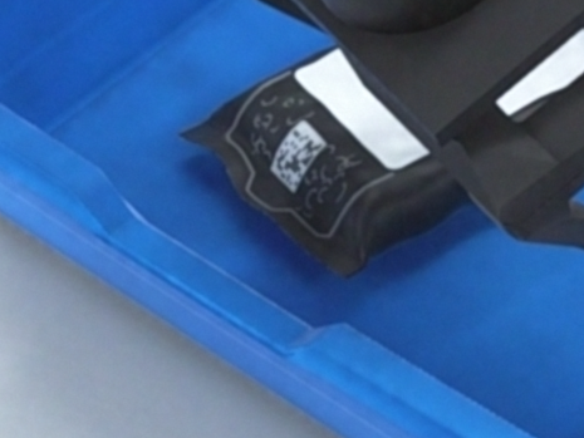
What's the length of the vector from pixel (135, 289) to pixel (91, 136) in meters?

Approximately 0.081 m

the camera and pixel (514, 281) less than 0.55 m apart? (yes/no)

No

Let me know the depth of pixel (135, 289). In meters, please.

Approximately 1.001 m

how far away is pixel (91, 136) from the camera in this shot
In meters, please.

Approximately 1.067 m

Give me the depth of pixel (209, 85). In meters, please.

Approximately 1.077 m

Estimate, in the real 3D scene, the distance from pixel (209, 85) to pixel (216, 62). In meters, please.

Approximately 0.011 m

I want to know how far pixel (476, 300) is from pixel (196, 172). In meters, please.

Approximately 0.102 m

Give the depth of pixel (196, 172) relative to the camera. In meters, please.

Approximately 1.051 m

